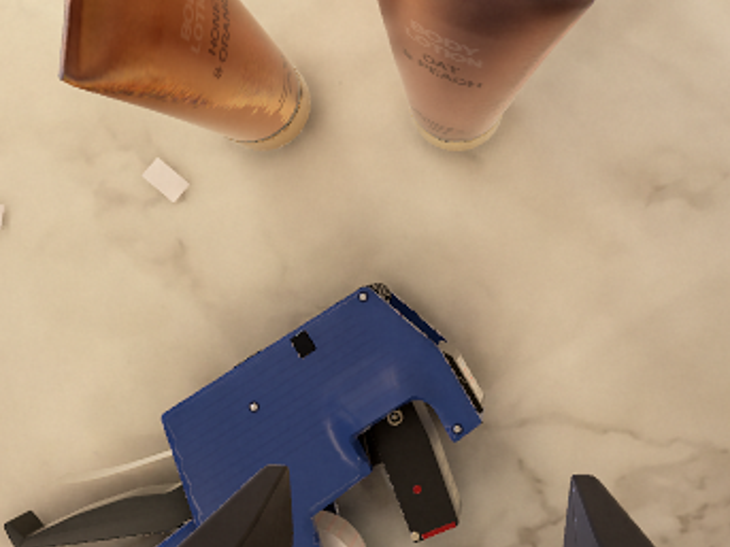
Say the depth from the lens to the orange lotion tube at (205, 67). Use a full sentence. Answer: From where the picture was taken, the orange lotion tube at (205, 67) is about 277mm away.
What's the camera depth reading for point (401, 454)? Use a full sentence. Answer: Point (401, 454) appears at a camera distance of 359mm.
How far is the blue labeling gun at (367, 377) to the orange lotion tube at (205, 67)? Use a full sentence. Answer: distance from the blue labeling gun at (367, 377) to the orange lotion tube at (205, 67) is roughly 147mm
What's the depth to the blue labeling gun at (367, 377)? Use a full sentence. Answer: The picture puts the blue labeling gun at (367, 377) at a depth of 351mm.
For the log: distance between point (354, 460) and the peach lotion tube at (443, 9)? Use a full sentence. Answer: The estimated distance from the peach lotion tube at (443, 9) to point (354, 460) is 199mm.
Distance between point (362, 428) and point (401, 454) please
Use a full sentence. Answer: The distance separating point (362, 428) and point (401, 454) is roughly 24mm.
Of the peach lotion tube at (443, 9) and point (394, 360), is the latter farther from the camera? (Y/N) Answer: Y
